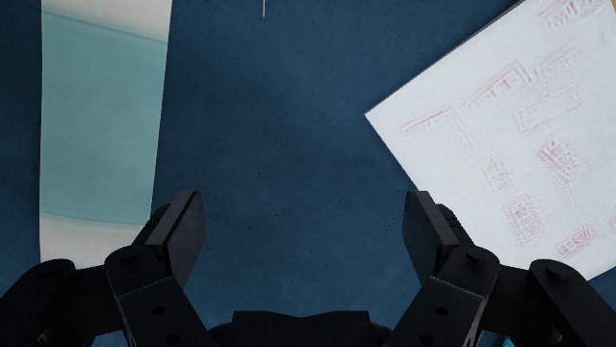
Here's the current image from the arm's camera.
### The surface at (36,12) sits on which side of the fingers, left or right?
left

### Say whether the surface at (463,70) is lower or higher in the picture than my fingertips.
higher

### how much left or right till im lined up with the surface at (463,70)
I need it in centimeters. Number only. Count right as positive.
+9.3

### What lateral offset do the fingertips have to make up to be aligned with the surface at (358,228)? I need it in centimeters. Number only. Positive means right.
+3.8

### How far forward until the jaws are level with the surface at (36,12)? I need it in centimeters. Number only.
9.6

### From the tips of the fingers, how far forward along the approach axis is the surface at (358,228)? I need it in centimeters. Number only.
9.9

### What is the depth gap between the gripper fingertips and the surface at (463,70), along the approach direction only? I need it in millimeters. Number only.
99

